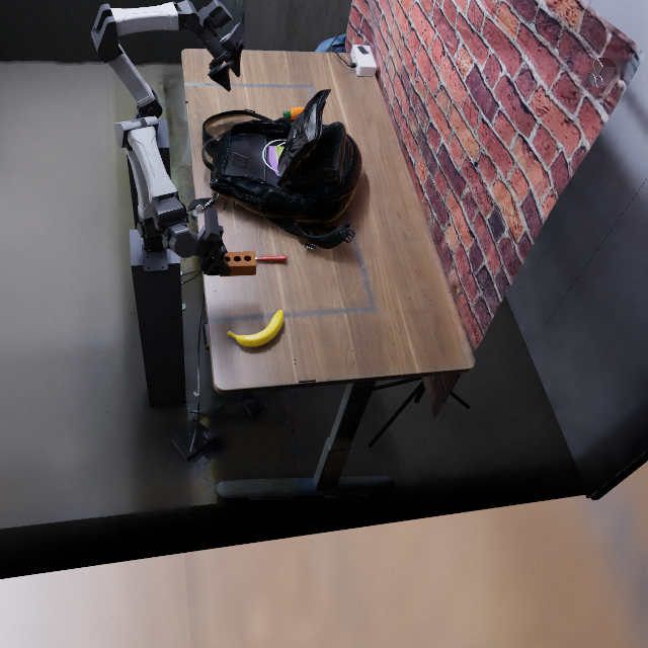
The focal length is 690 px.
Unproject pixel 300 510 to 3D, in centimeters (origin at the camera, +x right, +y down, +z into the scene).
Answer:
(-8.8, 68.7, 254.7)

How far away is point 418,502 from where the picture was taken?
103.57 inches

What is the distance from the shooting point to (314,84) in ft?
8.543

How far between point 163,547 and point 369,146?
1575mm

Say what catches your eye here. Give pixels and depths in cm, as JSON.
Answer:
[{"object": "white power outlet box", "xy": [366, 64], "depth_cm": 264.5}, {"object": "black backpack", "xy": [314, 153], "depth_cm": 215.9}, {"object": "yellow banana", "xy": [255, 339], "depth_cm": 187.1}, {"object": "orange brick block", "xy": [242, 258], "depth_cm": 186.9}]

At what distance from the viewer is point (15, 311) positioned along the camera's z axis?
2863 millimetres

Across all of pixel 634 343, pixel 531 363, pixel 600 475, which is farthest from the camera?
pixel 531 363

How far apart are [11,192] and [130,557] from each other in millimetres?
1830

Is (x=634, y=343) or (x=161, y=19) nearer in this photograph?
(x=161, y=19)

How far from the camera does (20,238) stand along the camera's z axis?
3.082 m

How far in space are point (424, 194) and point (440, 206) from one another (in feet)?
0.391

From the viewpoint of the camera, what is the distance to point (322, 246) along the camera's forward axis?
82.73 inches

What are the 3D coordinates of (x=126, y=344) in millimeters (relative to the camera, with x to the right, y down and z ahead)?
(-814, 85, 2846)

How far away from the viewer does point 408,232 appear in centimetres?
223.0

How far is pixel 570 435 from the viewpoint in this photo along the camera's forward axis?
9.327 feet

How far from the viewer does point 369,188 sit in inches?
91.36

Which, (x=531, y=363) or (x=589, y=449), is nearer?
(x=589, y=449)

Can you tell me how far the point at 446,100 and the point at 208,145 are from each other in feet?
2.581
